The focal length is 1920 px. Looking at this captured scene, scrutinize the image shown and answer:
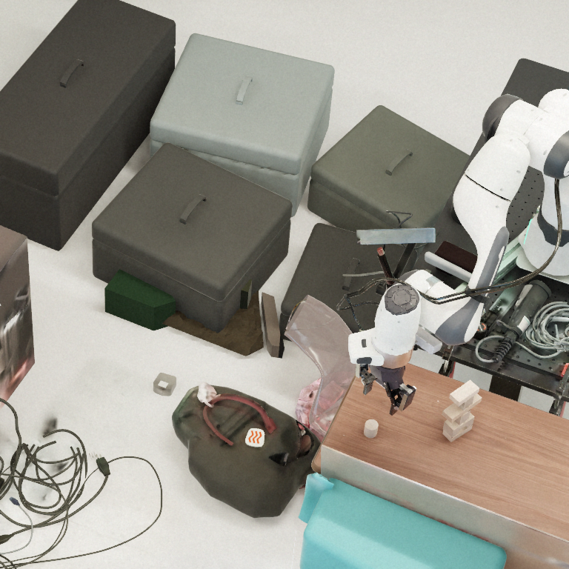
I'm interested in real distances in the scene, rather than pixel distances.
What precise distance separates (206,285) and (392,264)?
52.9cm

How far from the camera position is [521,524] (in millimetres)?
3800

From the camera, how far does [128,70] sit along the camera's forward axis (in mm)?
5389

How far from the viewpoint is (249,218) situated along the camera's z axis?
17.036 ft

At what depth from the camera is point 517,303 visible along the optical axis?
171.70 inches

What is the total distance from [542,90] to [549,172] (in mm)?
1077

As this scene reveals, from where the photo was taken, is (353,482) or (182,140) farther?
(182,140)

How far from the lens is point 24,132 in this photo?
5.21 metres

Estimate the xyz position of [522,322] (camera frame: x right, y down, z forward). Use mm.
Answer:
(535, 86, 4322)

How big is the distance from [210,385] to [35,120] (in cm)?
91.9

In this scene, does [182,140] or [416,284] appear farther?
[182,140]

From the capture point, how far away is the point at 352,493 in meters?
3.98

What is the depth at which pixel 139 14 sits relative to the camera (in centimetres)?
554.2

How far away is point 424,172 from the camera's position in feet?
17.71

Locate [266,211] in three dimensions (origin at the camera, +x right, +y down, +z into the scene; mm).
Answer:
(-49, -198, 5212)

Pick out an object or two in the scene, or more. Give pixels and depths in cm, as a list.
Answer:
- coiled grey cable (551, 341): 428.9 cm
- enabling switch (525, 313): 433.5 cm
- rucksack (227, 445): 480.3 cm

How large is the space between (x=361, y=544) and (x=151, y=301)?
1427 millimetres

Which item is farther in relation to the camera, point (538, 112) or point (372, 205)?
point (372, 205)
